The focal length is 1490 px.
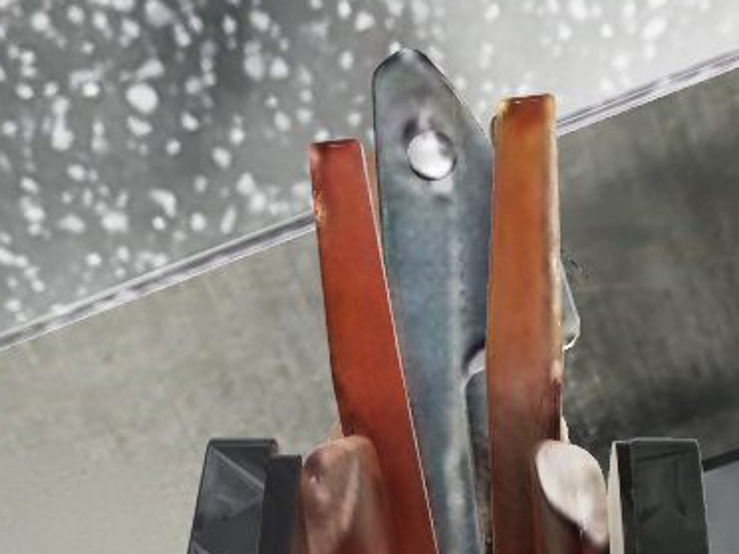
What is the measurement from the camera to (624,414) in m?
1.099

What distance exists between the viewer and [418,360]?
12.9 cm

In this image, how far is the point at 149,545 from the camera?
3.763 feet

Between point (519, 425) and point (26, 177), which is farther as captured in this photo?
point (26, 177)

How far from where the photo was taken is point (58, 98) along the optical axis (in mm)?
168

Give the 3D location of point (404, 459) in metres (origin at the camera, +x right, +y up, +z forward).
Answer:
(0.003, -0.015, 0.126)

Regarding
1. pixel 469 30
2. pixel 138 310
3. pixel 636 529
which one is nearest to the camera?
pixel 636 529

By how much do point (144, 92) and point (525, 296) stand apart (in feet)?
0.201

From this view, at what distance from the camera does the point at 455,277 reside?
129 millimetres

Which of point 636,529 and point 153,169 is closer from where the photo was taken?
point 636,529

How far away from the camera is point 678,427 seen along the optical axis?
3.611ft

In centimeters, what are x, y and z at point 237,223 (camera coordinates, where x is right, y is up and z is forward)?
(-1.5, 0.6, 17.2)

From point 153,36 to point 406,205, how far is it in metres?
0.050

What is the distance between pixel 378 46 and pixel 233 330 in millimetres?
936

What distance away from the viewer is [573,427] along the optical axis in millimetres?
1104

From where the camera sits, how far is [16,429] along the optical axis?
112.3 centimetres

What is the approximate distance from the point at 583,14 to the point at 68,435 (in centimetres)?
100.2

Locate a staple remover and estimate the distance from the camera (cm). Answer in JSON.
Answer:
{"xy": [471, 265], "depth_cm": 12.9}
